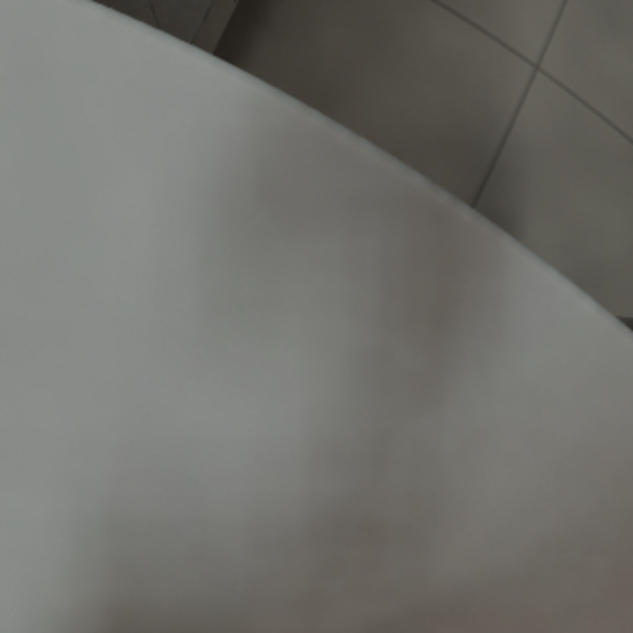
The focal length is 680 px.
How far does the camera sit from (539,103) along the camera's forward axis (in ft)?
2.970

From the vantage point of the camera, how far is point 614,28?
3.039 feet

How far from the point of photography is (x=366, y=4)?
85.3 centimetres

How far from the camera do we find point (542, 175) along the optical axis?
910 millimetres

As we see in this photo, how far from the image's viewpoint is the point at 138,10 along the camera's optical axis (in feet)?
1.857

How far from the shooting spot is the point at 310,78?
2.767 feet

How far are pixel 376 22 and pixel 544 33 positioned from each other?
254 millimetres

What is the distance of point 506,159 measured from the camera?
0.899m

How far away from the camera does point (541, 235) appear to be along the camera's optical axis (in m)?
0.914

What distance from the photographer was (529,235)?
0.910 metres

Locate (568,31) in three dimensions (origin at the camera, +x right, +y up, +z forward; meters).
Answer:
(0.381, 0.428, 0.911)

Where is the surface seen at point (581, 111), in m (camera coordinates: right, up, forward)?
(0.391, 0.307, 0.919)

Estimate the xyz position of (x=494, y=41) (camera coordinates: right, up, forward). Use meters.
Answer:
(0.258, 0.389, 0.889)
